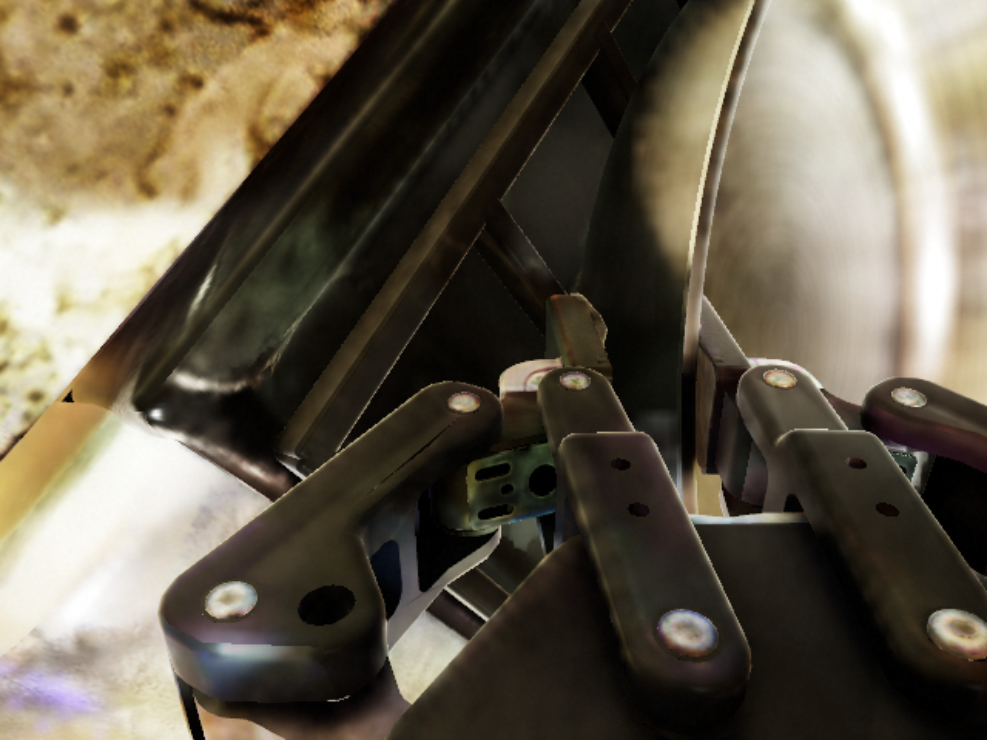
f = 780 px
### How far left/right, up/down and in/out from the fingertips is the stove near (596, 20)? No need to be exact.
0 cm left, 6 cm up and 7 cm forward, gripper frame.

